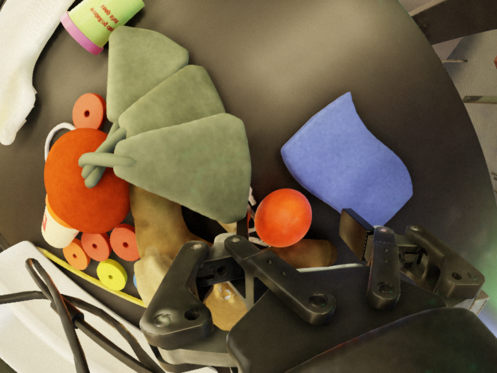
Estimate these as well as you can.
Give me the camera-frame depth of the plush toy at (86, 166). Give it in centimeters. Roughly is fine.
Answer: It's about 12 centimeters away.
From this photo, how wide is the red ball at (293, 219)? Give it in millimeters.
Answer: Approximately 42 millimeters.
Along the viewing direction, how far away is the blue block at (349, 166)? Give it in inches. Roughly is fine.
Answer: Maybe 7 inches.
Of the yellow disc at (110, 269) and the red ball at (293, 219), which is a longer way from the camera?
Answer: Looks like the yellow disc.
